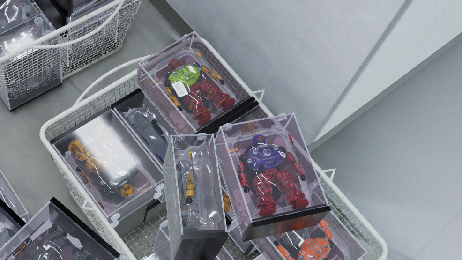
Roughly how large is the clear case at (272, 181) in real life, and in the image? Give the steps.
True span ≈ 12.2 cm
Edge pixels: (253, 119), (288, 231)
Span in the image = √((288 - 253)² + (231 - 119)²) = 117 px
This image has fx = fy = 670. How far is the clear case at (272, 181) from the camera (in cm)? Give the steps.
Distance from the camera = focal length · true span / span in the image = 670 · 12.2 / 117 = 69.9 cm
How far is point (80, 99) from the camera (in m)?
0.787
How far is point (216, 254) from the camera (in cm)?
71.7
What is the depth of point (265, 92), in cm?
84.7
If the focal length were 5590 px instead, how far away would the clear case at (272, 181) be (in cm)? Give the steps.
Distance from the camera = focal length · true span / span in the image = 5590 · 12.2 / 117 = 582.9 cm
